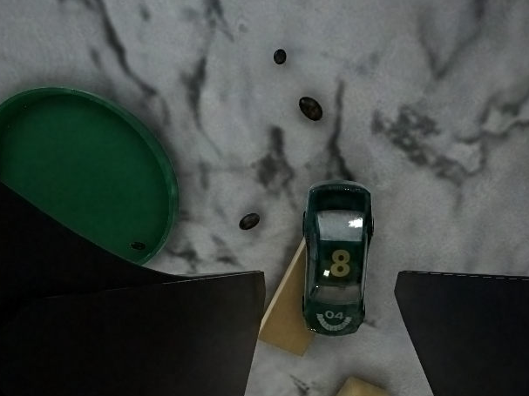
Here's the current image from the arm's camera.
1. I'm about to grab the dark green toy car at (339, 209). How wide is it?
Around 0.024 meters
